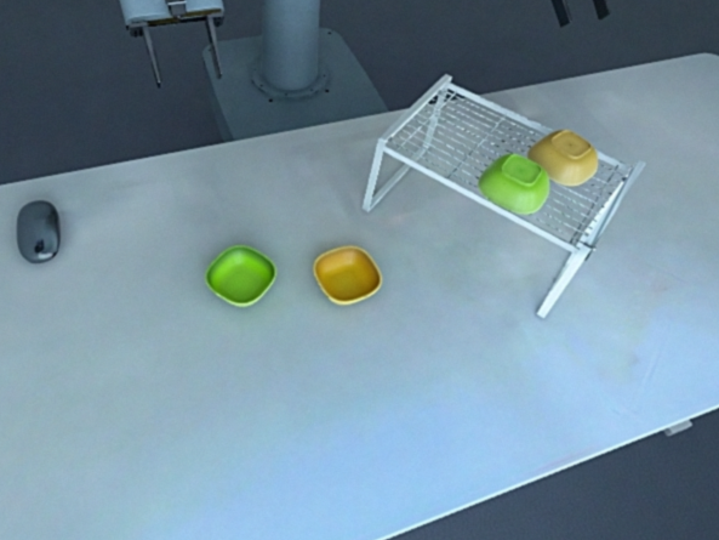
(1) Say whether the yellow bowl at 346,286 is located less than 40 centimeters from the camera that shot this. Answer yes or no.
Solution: no
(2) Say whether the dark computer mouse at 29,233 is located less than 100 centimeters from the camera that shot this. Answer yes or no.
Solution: yes
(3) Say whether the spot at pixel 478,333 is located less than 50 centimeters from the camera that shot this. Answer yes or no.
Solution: no
